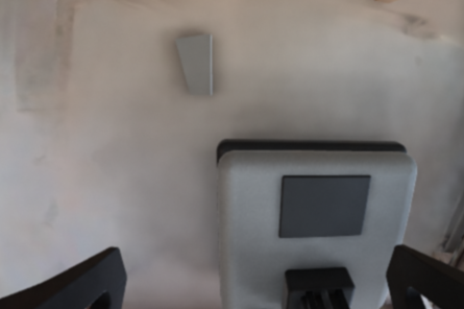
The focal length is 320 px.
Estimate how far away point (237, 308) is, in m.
0.77
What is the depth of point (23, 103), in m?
0.80
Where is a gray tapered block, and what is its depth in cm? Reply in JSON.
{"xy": [199, 54], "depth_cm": 73.5}
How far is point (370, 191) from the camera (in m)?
0.67
